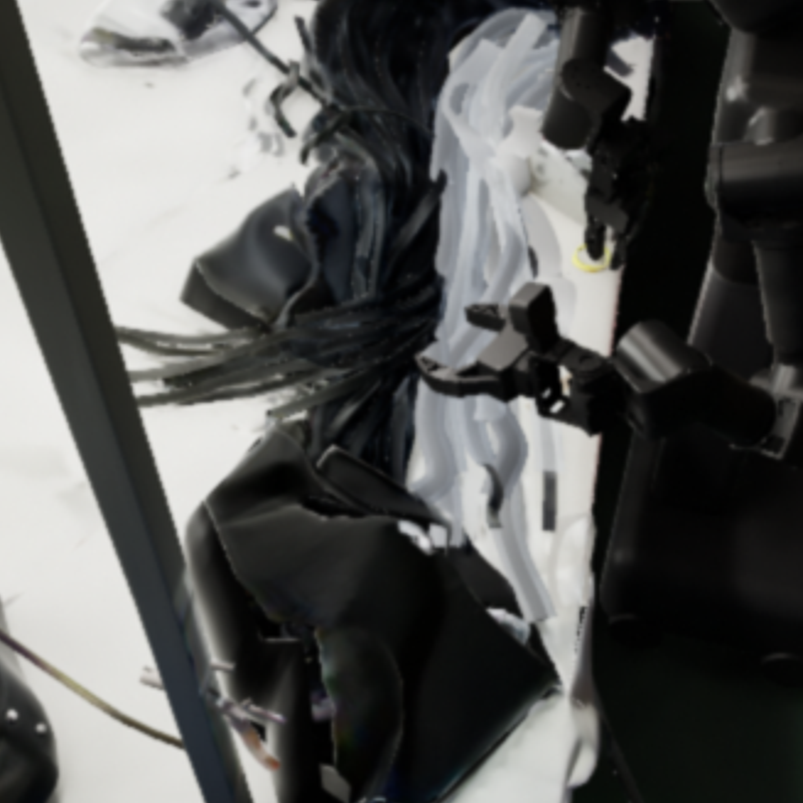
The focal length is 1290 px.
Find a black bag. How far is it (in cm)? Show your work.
Location: (428, 710)
Endpoints: (252, 443), (446, 800)
Size in the image = sqrt((446 - 252)**2 + (800 - 443)**2) = 406 px
True size ~ 50.1 cm
Distance = focal length * true size / size in the image = 1290 * 50.1 / 406 = 159.2 cm
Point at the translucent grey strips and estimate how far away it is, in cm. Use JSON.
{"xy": [521, 42], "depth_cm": 235.1}
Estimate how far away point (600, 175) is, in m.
1.86
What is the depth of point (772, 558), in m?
2.24
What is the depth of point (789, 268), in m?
1.55
